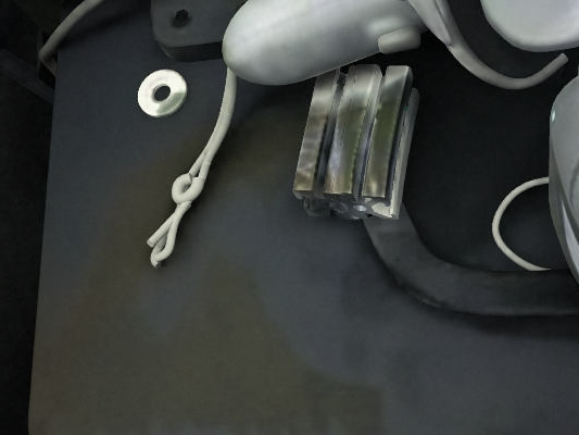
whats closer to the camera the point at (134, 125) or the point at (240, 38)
The point at (240, 38)

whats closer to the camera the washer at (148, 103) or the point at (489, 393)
The point at (489, 393)

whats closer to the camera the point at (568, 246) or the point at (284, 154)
The point at (568, 246)

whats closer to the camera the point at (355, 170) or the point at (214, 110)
The point at (355, 170)

